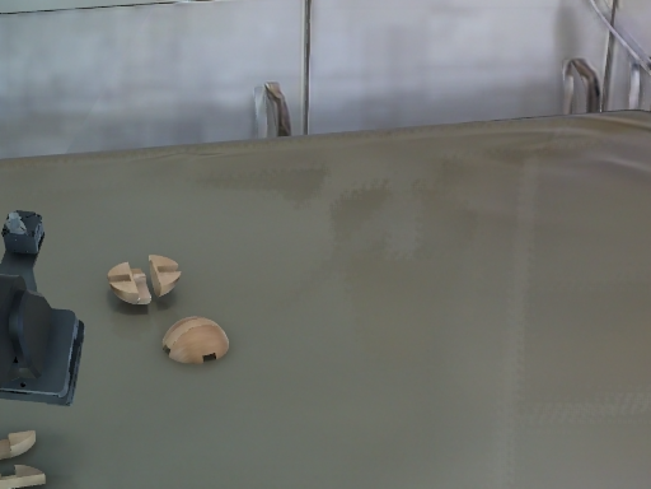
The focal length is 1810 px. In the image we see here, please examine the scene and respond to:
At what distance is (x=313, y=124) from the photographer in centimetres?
214.5

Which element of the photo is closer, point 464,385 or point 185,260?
point 464,385

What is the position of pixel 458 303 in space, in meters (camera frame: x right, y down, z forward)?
(0.122, 0.054, 1.665)

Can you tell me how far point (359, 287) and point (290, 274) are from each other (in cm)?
6.7

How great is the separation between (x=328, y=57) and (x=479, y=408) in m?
0.695

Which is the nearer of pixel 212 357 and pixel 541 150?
pixel 212 357

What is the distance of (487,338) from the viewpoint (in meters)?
1.616

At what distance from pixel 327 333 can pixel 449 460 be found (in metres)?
0.209

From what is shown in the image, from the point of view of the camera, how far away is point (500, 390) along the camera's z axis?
1546 mm

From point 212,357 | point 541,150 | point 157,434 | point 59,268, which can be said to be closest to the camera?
point 157,434

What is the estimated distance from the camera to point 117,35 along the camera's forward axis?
2031 millimetres

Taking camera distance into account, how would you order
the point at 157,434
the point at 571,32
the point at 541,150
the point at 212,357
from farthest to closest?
the point at 571,32, the point at 541,150, the point at 212,357, the point at 157,434

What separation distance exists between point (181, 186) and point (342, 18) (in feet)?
1.159

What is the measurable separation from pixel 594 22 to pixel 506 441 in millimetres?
823

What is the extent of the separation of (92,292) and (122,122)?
18.09 inches

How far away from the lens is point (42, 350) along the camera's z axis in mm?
1325

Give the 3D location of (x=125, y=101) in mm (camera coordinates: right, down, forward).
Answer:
(-230, -164, 2074)

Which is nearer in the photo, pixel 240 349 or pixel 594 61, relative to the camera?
pixel 240 349

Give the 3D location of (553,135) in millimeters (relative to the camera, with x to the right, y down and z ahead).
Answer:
(249, -118, 1971)

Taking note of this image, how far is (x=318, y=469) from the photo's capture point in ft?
4.734

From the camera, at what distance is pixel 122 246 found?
1.740 meters

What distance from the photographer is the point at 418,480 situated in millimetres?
1434

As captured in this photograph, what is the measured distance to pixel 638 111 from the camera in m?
2.030
